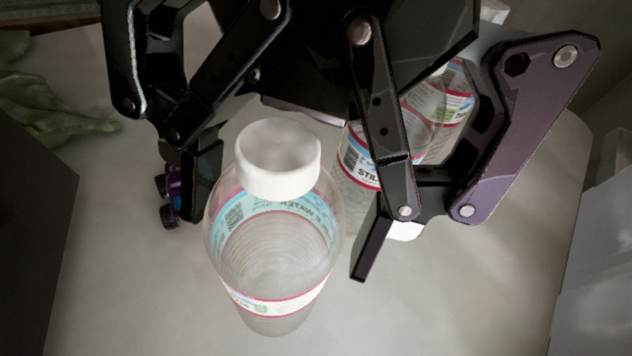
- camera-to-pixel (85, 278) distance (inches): 8.8
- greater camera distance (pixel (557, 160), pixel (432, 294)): pixel (557, 160)
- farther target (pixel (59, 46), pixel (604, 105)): pixel (604, 105)
